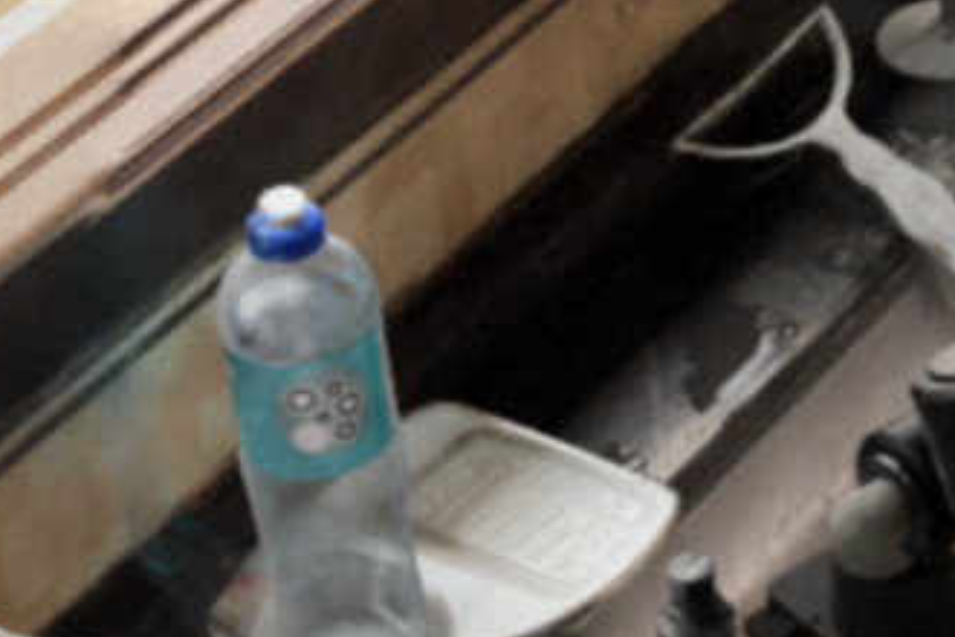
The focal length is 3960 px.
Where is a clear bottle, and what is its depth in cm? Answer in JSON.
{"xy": [276, 343], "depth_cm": 153.8}
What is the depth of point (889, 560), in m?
1.590
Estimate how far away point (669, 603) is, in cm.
148.8
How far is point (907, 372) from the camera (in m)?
1.958
